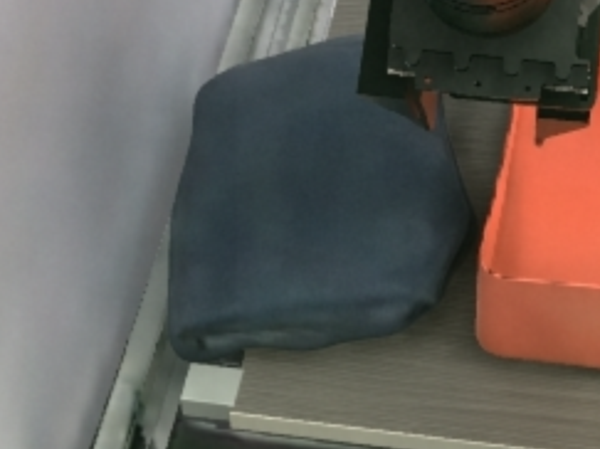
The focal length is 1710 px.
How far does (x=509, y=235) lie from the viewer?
0.83 metres

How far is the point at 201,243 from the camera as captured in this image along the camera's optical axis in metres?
0.83

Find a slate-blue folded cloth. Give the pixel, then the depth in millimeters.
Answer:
(300,171), 831 millimeters

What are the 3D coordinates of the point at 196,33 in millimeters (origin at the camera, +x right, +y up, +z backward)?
(-58, 107, -956)

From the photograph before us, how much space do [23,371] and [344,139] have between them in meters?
0.20

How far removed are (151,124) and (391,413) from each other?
0.709ft

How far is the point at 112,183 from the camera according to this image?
0.83 metres

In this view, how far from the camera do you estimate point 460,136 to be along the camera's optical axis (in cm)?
88.2

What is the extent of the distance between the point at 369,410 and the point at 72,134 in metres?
0.18

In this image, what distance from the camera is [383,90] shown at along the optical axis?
0.70m

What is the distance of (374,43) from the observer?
706mm

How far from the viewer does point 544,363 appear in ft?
2.56

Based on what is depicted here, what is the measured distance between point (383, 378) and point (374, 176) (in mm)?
101

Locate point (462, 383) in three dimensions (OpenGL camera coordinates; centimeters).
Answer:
(7.4, -7.2, -77.5)

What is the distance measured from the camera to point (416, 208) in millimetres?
804
